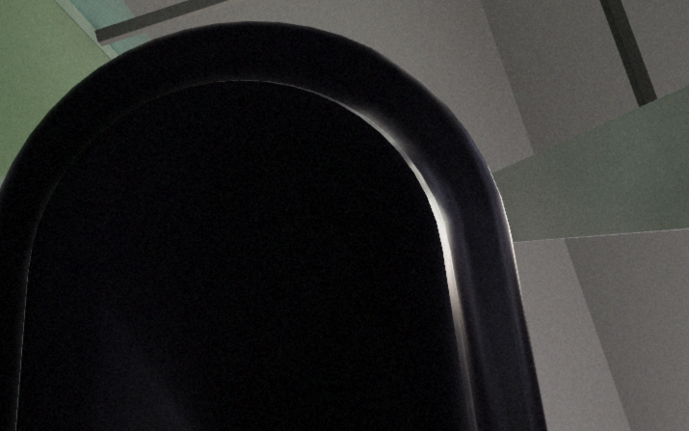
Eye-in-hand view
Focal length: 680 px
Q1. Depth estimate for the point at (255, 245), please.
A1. Approximately 9.8 cm.

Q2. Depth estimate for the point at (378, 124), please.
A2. Approximately 11.5 cm.

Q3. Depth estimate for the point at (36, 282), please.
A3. Approximately 9.0 cm.

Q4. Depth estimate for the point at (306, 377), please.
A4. Approximately 9.4 cm.

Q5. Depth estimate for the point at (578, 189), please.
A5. Approximately 193.3 cm.

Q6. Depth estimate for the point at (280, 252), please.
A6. Approximately 9.8 cm.

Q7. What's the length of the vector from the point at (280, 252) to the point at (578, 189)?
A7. Approximately 194.3 cm.

